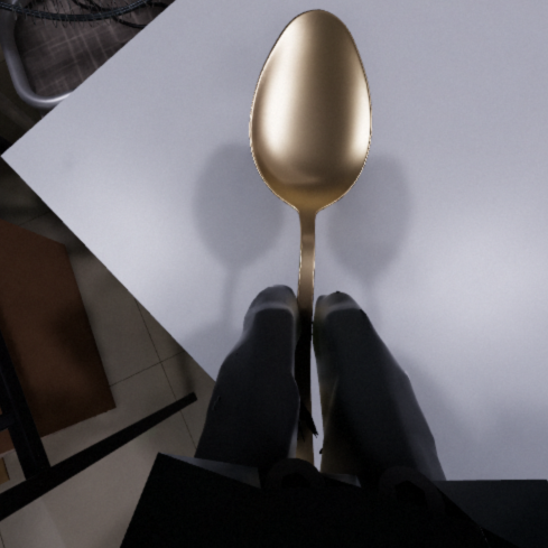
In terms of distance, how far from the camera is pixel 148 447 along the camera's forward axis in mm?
836

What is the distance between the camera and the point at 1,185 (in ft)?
3.379

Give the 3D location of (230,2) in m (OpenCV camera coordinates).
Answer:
(-0.026, -0.159, 0.194)

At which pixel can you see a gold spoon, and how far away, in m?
(317, 54), 0.117 m

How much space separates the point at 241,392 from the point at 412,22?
0.745 ft

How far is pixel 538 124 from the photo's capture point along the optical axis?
168 mm

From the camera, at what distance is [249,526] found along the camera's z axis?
2.1 cm

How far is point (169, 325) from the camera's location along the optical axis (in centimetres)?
15.5

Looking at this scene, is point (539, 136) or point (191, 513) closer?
point (191, 513)

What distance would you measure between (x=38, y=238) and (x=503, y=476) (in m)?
1.077

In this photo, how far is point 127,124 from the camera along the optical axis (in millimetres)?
180

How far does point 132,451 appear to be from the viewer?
0.836 metres

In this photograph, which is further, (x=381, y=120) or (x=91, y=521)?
(x=91, y=521)

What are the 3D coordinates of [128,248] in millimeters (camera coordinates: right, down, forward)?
(-78, -13, 165)

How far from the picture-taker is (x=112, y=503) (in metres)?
0.808

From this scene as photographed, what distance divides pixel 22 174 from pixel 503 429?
28.3 cm

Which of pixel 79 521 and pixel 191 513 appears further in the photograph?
pixel 79 521

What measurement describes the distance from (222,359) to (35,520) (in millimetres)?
1130
